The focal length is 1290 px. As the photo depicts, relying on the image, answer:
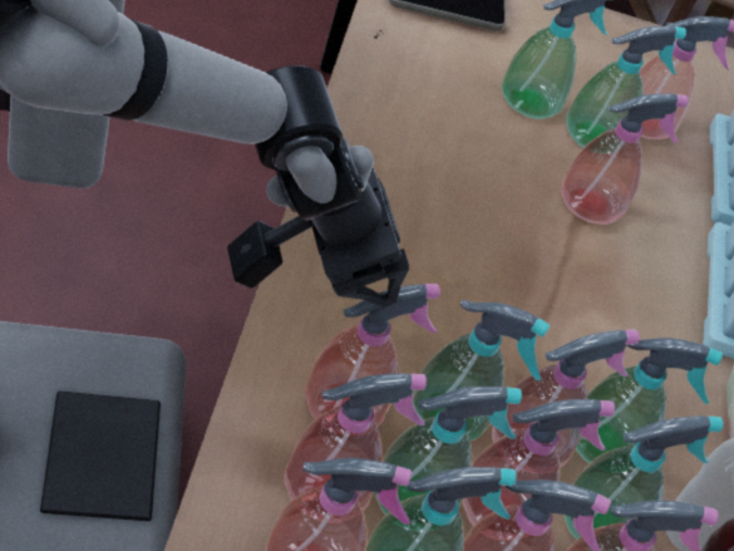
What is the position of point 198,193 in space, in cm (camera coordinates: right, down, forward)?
(-32.3, -15.7, 249.9)

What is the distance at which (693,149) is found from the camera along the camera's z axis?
173.3 centimetres

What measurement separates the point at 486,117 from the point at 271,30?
1293 mm

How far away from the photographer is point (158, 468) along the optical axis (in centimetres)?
186.3

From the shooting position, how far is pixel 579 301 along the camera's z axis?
1.498 metres

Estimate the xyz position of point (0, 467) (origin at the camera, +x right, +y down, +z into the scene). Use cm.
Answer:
(-50.4, 26.4, 180.5)

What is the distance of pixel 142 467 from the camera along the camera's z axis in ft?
6.064

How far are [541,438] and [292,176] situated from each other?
0.377 m

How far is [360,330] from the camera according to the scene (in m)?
1.221

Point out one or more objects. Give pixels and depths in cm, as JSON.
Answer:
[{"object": "green spray bottle", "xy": [528, 85], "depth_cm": 164.9}]

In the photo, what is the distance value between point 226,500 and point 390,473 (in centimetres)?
23.2

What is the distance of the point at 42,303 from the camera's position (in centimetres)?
224.8

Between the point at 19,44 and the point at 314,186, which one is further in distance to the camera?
the point at 314,186

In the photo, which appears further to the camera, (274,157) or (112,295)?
(112,295)

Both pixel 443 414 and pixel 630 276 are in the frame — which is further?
pixel 630 276

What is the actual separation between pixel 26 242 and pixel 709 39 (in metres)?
1.277

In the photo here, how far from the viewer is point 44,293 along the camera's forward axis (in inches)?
89.09

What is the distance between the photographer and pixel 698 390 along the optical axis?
1.263 m
